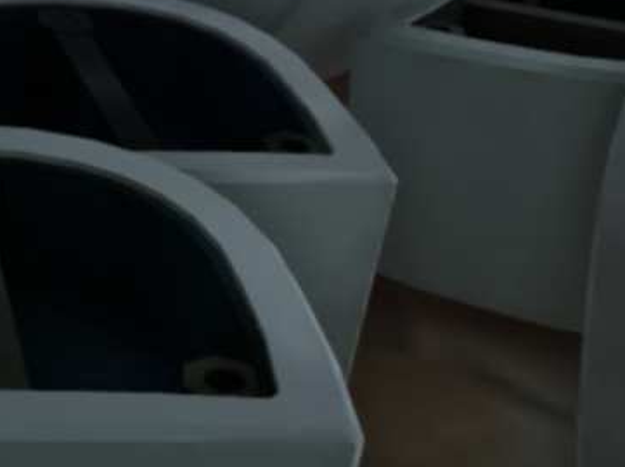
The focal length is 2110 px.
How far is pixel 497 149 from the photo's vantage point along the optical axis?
21.4 cm

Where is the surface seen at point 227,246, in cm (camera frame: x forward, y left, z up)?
(15.5, 0.6, -0.1)

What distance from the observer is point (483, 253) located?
0.715 feet

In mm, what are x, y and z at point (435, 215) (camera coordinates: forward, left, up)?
(219, -13, 2)

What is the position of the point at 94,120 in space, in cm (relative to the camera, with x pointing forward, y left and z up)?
(18.7, 1.9, 1.0)

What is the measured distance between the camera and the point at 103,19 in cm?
20.4

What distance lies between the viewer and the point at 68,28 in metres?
0.199

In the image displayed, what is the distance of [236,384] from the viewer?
5.59 inches

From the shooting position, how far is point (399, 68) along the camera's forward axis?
21.6 cm

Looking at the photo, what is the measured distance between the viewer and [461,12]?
23.3cm

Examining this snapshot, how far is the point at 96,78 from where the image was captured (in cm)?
19.1

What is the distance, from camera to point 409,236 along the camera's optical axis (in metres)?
0.221
